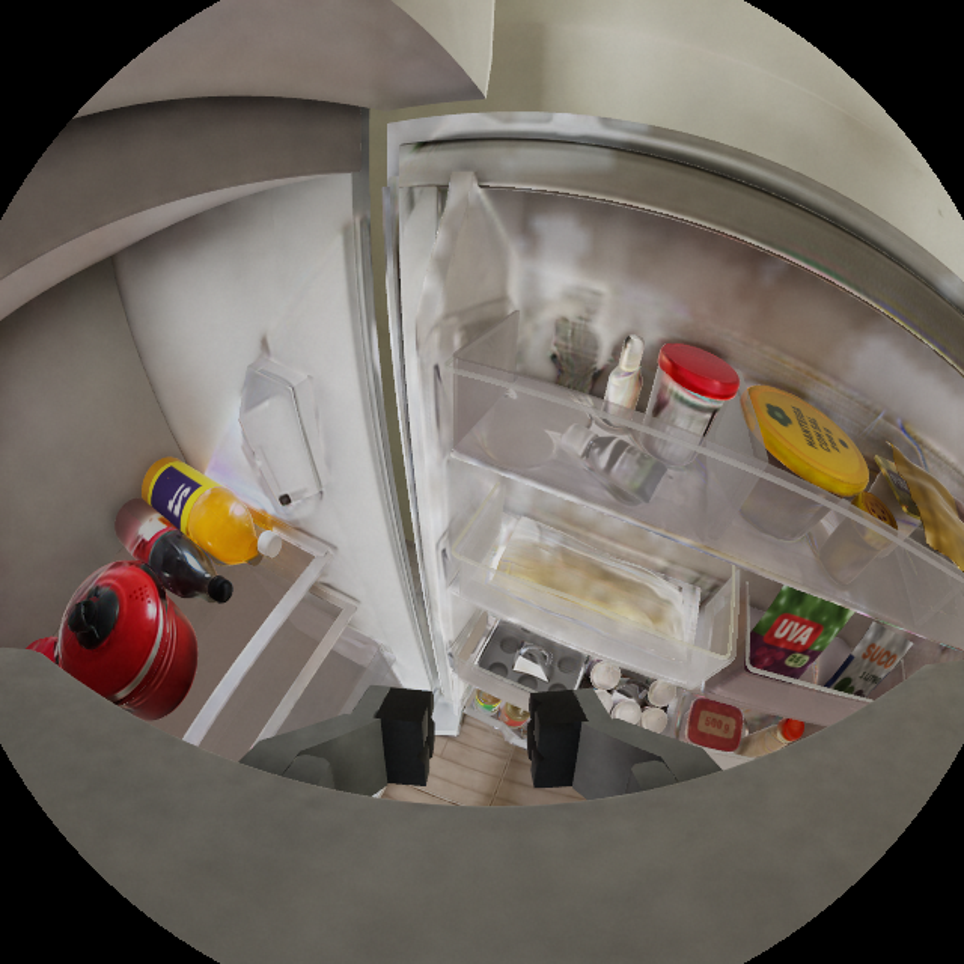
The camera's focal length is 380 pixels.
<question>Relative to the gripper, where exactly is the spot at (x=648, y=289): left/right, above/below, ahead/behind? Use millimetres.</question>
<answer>112 millimetres right, 194 millimetres up, 125 millimetres forward.</answer>
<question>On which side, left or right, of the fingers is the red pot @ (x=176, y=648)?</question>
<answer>Left.</answer>
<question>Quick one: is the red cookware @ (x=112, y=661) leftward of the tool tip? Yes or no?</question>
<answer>Yes.</answer>
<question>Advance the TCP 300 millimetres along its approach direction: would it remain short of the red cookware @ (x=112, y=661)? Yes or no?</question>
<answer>No.</answer>
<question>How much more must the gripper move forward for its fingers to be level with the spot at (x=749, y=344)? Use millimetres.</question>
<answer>Around 114 millimetres.</answer>
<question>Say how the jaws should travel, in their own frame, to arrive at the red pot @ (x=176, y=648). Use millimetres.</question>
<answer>329 millimetres left, 109 millimetres down, 210 millimetres forward.</answer>
